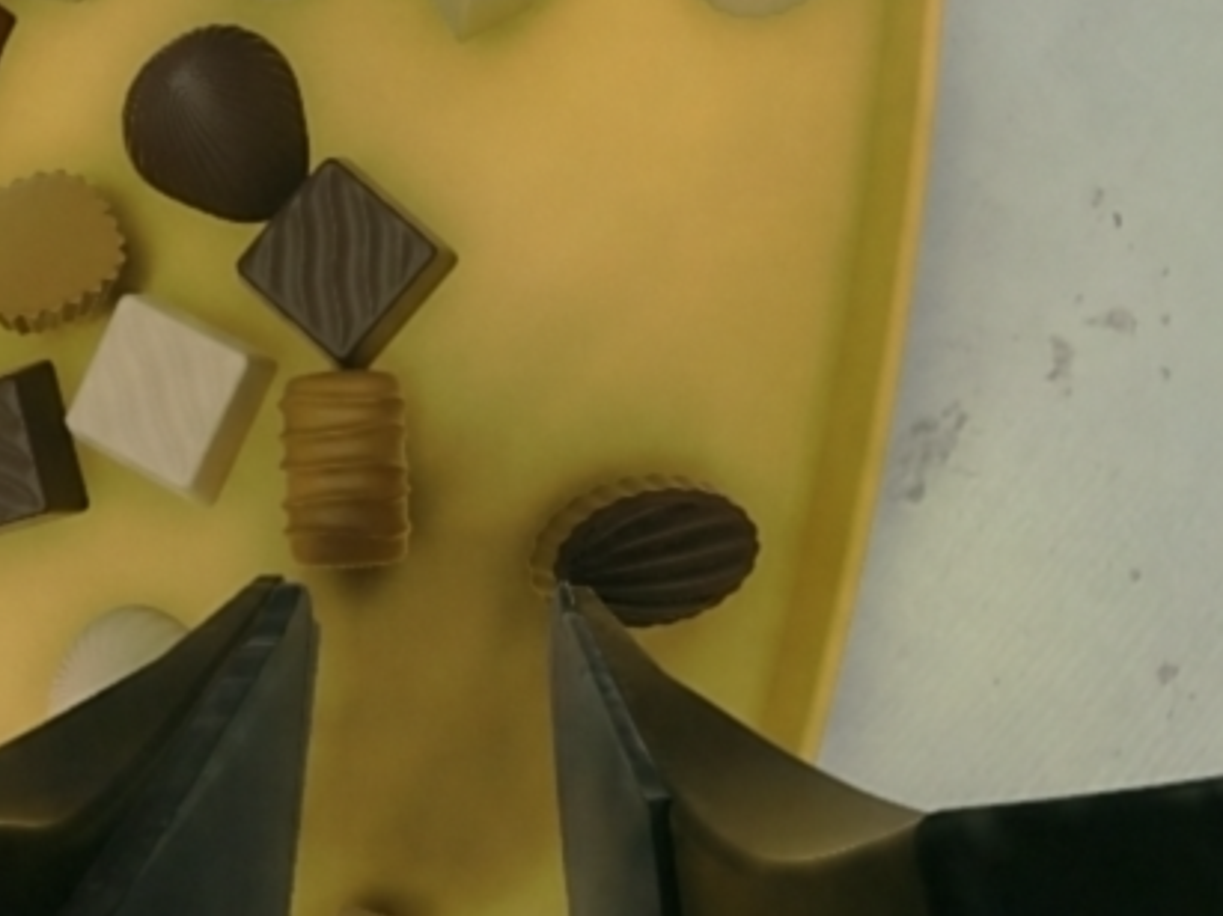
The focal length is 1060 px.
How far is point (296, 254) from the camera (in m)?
0.158
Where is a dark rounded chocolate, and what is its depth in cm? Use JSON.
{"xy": [200, 99], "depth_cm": 15.7}
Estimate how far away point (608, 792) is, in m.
0.095
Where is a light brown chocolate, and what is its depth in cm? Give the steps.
Pixel: (358, 489)
Edge pixels: (340, 372), (347, 567)
Size in pixels = √((347 − 340)² + (567 − 372)²) = 195 px
Actual size ≈ 3.0 cm
Distance = focal length × actual size ÷ size in pixels = 1060 × 3.0 ÷ 195 = 16.3 cm
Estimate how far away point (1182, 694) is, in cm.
18.2
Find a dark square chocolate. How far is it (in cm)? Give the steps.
Pixel: (385, 269)
Edge pixels: (280, 208), (408, 320)
Size in pixels = √((408 − 280)² + (320 − 208)²) = 170 px
Actual size ≈ 2.7 cm
Distance = focal length × actual size ÷ size in pixels = 1060 × 2.7 ÷ 170 = 16.8 cm
